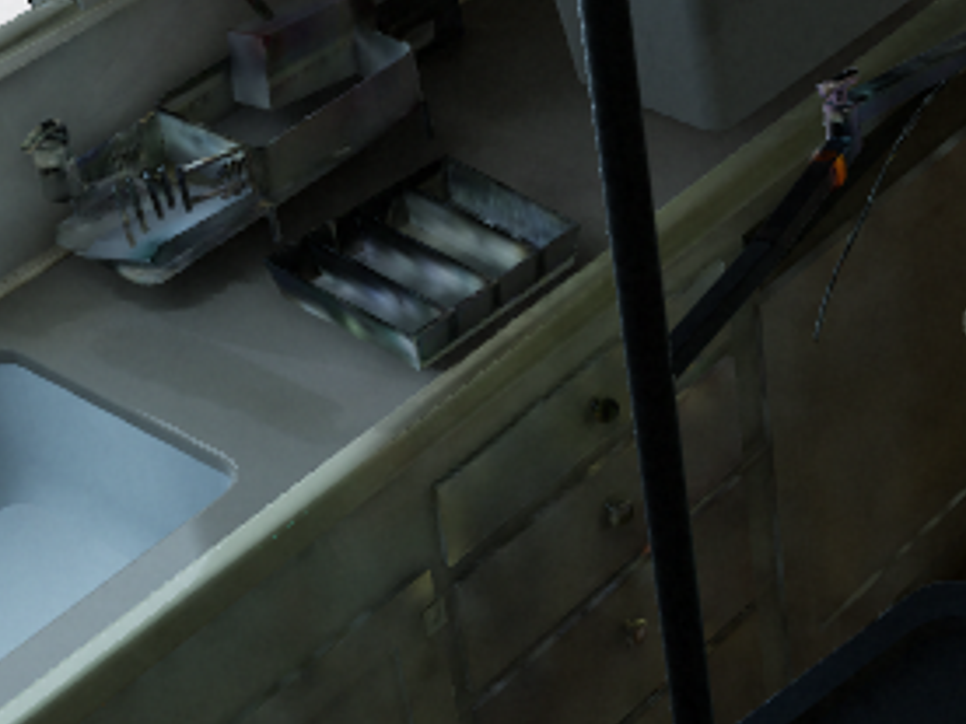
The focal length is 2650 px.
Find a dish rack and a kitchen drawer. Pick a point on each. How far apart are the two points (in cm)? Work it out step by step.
Dish rack: at (253, 141), depth ≈ 279.8 cm
Kitchen drawer: at (477, 477), depth ≈ 257.7 cm
Gap in the image plane ≈ 42.1 cm
Depth gap = 279.8 − 257.7 = 22.1 cm
Straight-line distance = √(gap in the image plane² + depth gap²) = √(42.1² + 22.1²) = 47.5 cm
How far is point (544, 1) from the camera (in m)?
3.07
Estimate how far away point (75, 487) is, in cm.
266.2
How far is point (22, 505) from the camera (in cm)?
269.2
